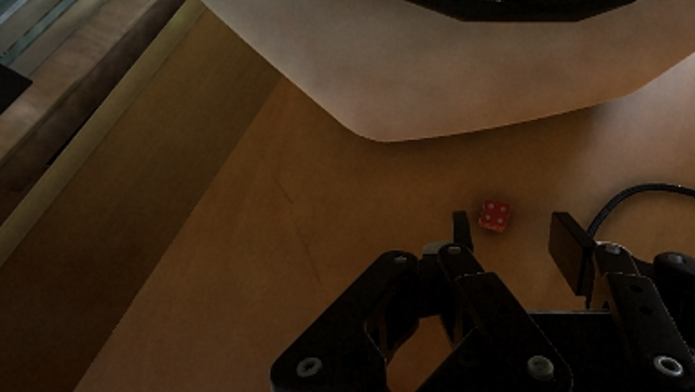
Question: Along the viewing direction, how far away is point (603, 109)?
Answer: 196mm.

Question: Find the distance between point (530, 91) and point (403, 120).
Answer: 62mm.

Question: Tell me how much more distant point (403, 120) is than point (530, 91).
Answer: 25mm.

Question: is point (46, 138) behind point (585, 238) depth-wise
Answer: Yes.

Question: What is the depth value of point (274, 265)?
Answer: 226mm.

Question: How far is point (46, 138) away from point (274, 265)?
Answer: 245mm.

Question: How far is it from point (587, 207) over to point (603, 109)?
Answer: 71mm.

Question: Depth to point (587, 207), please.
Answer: 183mm.

